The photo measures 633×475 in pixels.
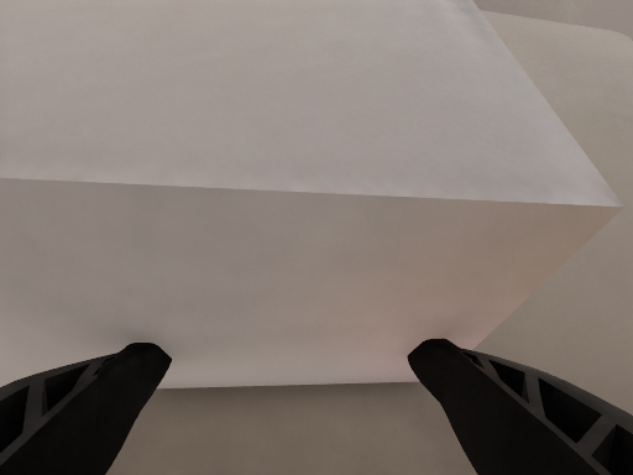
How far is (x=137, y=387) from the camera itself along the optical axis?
0.095m

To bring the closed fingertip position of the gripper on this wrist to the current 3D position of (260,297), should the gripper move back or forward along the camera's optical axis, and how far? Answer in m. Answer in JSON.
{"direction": "back", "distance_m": 0.034}

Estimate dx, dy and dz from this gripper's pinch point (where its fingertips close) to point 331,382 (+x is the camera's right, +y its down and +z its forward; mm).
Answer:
(14, 22, 33)

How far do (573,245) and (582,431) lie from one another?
3.8cm

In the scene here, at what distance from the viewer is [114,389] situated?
0.083 metres

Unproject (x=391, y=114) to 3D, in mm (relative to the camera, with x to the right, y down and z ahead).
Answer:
(16, -26, 73)

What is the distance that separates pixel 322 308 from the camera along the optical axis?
0.292 ft

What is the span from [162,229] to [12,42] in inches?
2.52

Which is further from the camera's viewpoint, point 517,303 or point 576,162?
point 517,303

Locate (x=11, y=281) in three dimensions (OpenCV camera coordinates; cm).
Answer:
(-6.5, 0.9, 7.5)

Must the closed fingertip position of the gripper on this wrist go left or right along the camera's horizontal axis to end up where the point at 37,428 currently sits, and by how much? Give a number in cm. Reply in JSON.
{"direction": "left", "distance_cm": 4.1}

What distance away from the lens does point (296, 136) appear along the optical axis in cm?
6.6

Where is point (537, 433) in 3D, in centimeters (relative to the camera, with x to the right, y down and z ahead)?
(4.1, 3.6, 6.5)

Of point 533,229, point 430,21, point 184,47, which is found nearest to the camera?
point 533,229

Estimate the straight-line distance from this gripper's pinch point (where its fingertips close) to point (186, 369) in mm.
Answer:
42

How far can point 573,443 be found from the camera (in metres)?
0.060

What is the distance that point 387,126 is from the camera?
0.070 metres

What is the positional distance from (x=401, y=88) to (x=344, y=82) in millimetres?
13

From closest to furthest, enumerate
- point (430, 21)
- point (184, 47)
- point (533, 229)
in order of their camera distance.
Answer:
point (533, 229) → point (184, 47) → point (430, 21)

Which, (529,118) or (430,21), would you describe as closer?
(529,118)

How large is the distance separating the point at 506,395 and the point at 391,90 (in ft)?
0.232

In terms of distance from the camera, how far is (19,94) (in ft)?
0.222

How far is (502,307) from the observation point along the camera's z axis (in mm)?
92

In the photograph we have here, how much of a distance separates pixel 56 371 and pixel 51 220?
43 mm

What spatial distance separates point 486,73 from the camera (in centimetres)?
8.9

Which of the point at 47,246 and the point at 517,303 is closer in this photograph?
the point at 47,246

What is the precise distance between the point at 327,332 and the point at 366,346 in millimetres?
20
